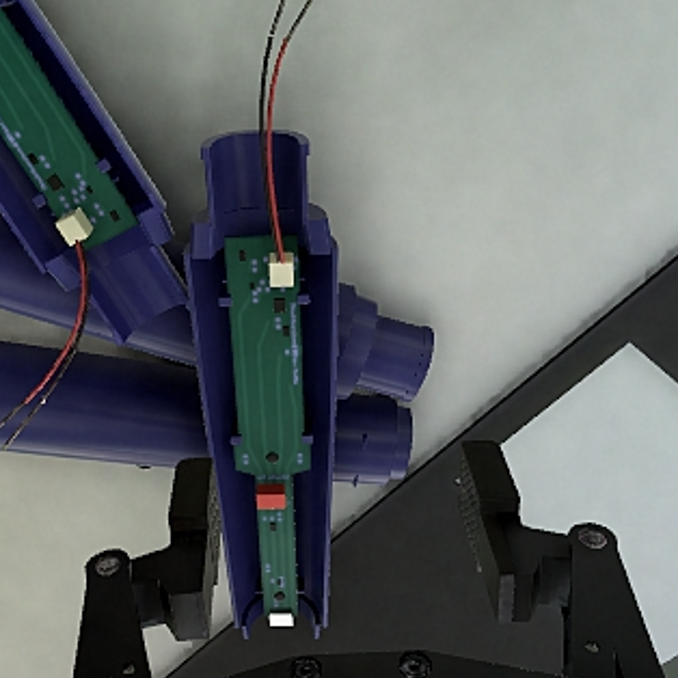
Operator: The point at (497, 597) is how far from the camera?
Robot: 15.6 centimetres
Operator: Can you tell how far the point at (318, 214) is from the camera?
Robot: 20.7 centimetres
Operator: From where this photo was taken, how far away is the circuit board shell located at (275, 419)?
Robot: 24.2 centimetres
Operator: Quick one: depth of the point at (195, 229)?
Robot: 20.4 centimetres
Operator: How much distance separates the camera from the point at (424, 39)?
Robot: 21.7 centimetres
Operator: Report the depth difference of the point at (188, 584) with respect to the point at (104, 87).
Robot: -6.6 centimetres
